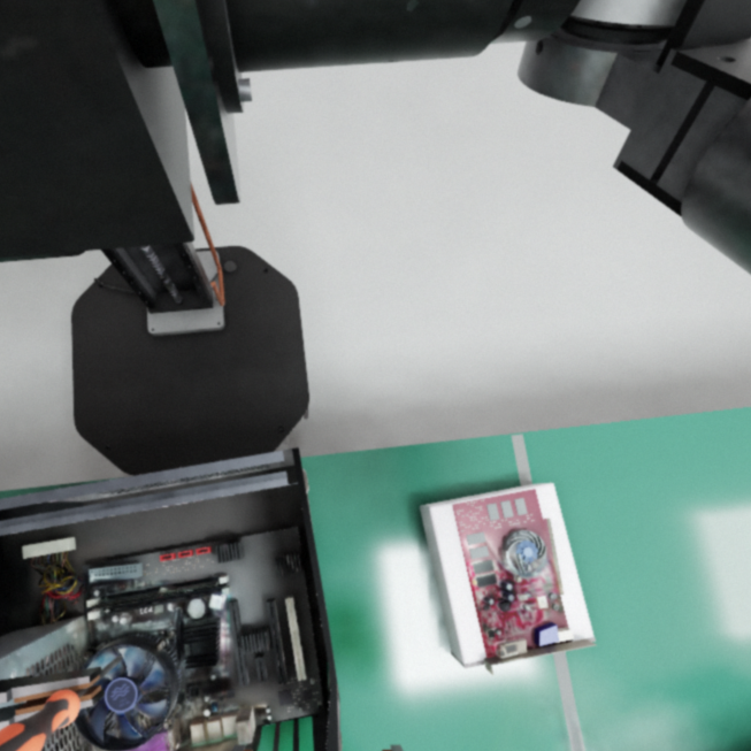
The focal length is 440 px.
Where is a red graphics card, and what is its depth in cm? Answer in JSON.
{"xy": [529, 626], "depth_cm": 47.0}
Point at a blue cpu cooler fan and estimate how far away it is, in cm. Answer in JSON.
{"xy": [142, 680], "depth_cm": 43.4}
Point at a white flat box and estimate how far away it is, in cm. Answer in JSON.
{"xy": [435, 530], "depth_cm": 48.6}
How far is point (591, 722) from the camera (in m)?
0.501
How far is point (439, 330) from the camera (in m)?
1.363
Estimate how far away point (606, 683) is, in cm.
50.8
